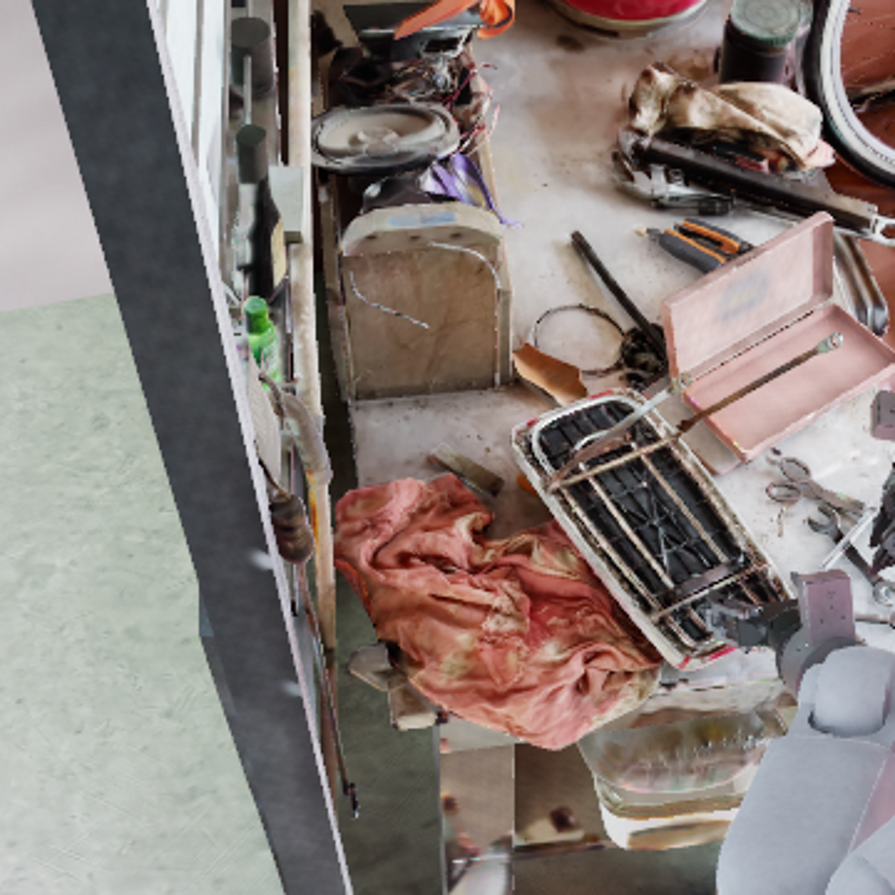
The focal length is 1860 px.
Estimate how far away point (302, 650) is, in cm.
251.2
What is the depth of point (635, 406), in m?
2.049
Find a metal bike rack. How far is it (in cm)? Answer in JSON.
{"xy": [670, 545], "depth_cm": 195.3}
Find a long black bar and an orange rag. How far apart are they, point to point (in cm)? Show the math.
Long black bar: at (672, 157), depth ≈ 232.0 cm
Orange rag: at (518, 635), depth ≈ 189.5 cm
Offset in the image plane ≈ 57.8 cm
Depth offset = 232.0 - 189.5 = 42.5 cm
Total distance = √(offset in the image plane² + depth offset²) = √(57.8² + 42.5²) = 71.7 cm
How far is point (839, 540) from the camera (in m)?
2.024
